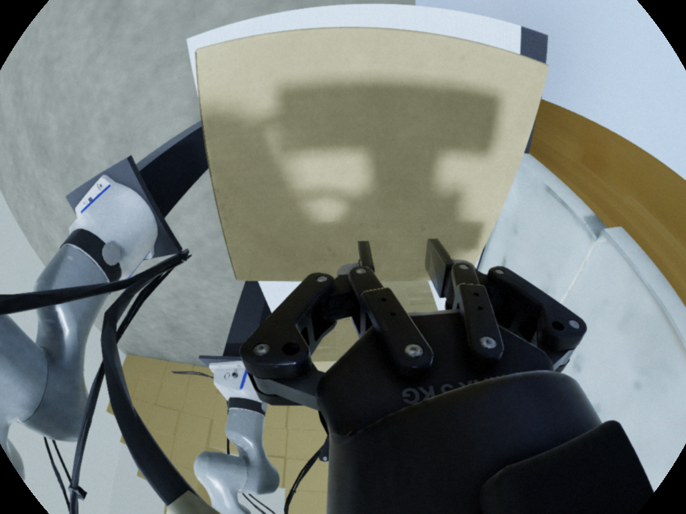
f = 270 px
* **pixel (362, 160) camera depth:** 16.3 centimeters
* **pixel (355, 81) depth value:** 12.9 centimeters
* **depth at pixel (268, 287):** 52.2 centimeters
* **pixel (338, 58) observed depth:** 12.0 centimeters
